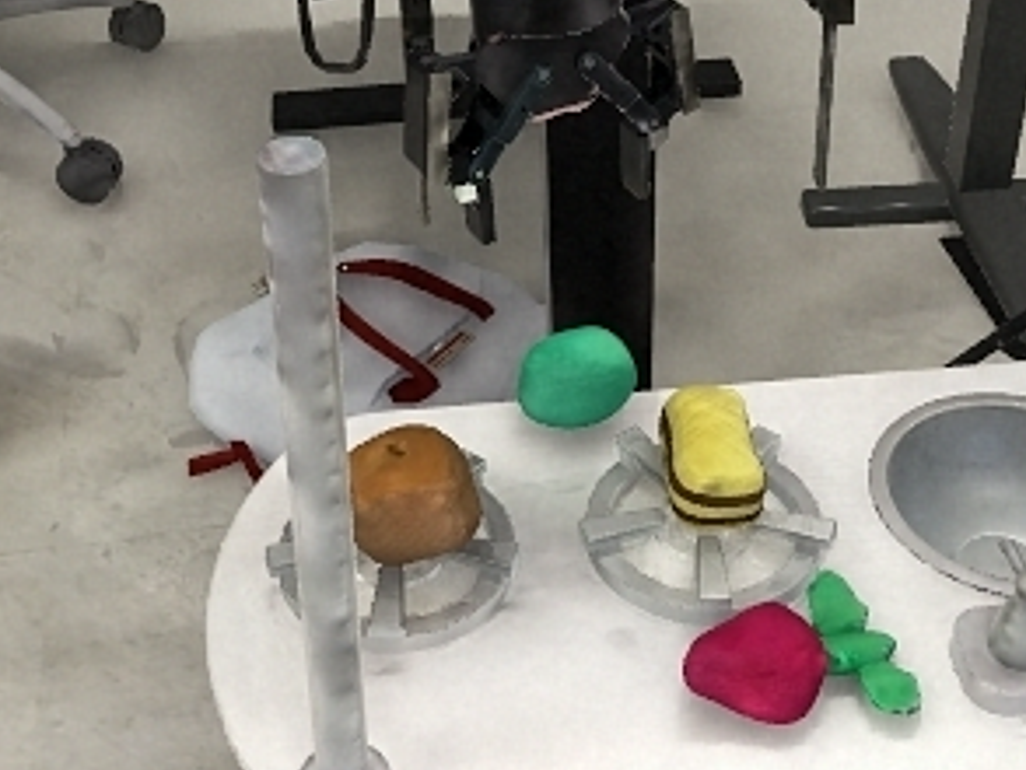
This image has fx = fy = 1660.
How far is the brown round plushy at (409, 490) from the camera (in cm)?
87.9
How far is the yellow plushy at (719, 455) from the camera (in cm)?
88.4
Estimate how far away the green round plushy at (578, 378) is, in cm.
97.1
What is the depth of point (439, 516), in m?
0.85
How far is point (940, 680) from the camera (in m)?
0.84
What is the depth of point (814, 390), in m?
1.02
